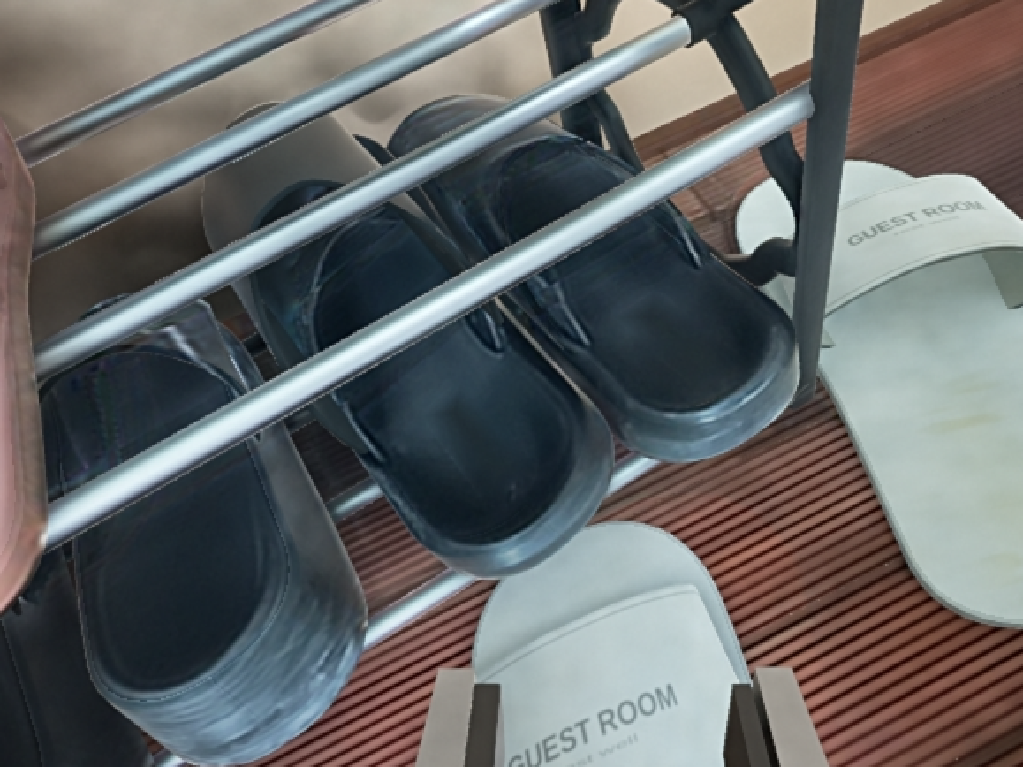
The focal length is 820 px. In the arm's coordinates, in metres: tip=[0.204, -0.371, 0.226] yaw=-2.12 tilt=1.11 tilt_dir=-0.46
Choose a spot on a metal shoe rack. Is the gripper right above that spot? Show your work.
Metal shoe rack: at (702, 4)
Spot straight below the gripper: below the picture
Error right in the picture ≈ 0.031 m
Error up in the picture ≈ 0.251 m
Picture right, in the arm's axes = (cos(yaw), sin(yaw)) = (cos(-2.12), sin(-2.12)) = (-0.522, -0.853)
Picture up, in the arm's axes = (-sin(yaw), cos(yaw)) = (0.853, -0.522)
Move = error right · picture right + error up · picture up = 0.031 · (-0.522, -0.853) + 0.251 · (0.853, -0.522) = (0.198, -0.157) m
Target = tip + move = (0.204, -0.371) + (0.198, -0.157) = (0.402, -0.528) m
Distance to move = √(0.198² + (-0.157)²) = 0.253 m
Lined up (within 0.02 m)? 0.253 ≥ 0.02, so no
